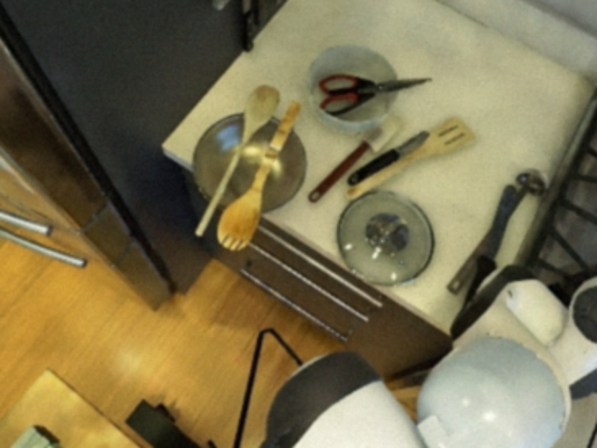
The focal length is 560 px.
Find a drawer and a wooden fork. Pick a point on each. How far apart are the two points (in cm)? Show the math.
Drawer: pixel (370, 347), depth ≈ 150.8 cm
Wooden fork: pixel (236, 215), depth ≈ 91.3 cm
Offset in the image plane ≈ 50.6 cm
Depth offset = 150.8 − 91.3 = 59.5 cm
Distance = √(offset in the image plane² + depth offset²) = √(50.6² + 59.5²) = 78.1 cm
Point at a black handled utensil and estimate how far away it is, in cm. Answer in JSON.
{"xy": [493, 246], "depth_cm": 99.8}
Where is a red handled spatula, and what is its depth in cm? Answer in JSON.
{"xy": [378, 139], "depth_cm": 107.4}
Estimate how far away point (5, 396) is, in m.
1.662
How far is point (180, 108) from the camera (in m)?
1.036
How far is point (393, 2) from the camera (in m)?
1.237
